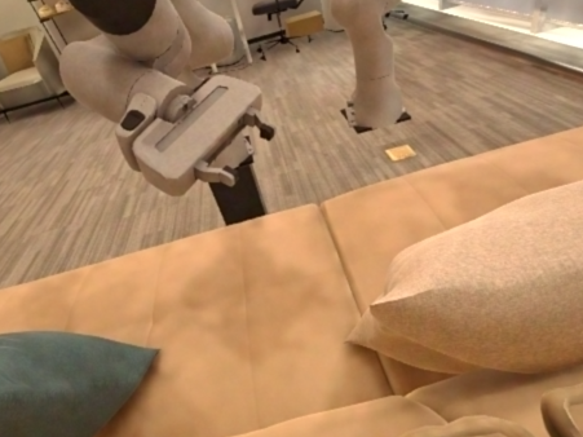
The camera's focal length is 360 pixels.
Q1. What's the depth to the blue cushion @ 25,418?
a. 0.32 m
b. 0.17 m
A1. a. 0.32 m

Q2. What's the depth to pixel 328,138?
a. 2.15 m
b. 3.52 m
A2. a. 2.15 m

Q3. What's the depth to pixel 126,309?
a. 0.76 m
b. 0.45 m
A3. a. 0.76 m

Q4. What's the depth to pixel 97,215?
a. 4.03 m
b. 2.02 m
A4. b. 2.02 m

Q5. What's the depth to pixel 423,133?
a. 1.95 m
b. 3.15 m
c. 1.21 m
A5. a. 1.95 m

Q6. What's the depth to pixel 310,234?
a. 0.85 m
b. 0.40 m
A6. a. 0.85 m

